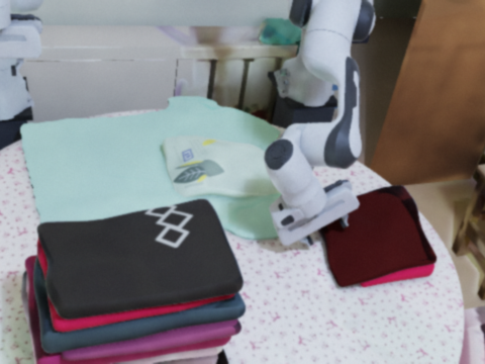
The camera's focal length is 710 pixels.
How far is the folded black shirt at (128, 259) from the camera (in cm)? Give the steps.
True span ≈ 31.4 cm
Edge pixels: (46, 272), (230, 245)
Span in the image = √((230 - 46)² + (272 - 245)²) = 186 px
Depth = focal length · true span / span in the image = 710 · 31.4 / 186 = 119.9 cm
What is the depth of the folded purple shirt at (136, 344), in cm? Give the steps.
True span ≈ 29.8 cm
Edge pixels: (62, 358), (241, 326)
Span in the image = √((241 - 62)² + (358 - 326)²) = 182 px
Depth = focal length · true span / span in the image = 710 · 29.8 / 182 = 116.3 cm
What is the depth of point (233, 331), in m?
1.23
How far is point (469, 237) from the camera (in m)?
2.86
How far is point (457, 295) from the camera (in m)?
1.66
